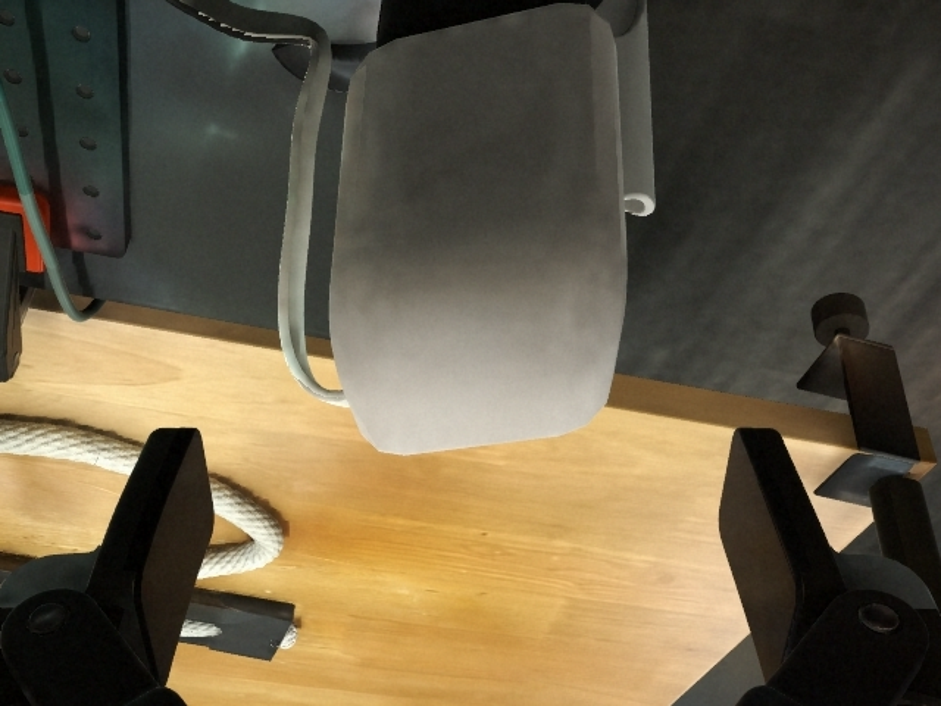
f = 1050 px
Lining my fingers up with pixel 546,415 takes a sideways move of 0.6 inches to the right.
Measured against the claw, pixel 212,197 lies left.
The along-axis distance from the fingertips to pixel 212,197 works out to 10.1 inches.
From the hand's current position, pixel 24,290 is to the left.
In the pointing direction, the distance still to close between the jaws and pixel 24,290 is 11.1 inches.
